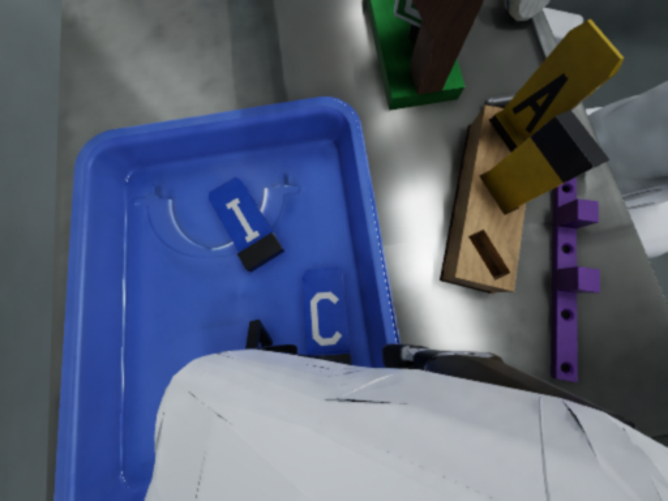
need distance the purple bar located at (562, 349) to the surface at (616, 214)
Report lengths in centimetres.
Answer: 13.4
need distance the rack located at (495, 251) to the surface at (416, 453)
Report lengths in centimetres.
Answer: 20.9
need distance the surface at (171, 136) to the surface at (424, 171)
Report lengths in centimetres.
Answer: 23.8
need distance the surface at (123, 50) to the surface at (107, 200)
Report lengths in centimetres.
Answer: 19.0
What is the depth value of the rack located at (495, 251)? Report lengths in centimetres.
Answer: 19.6
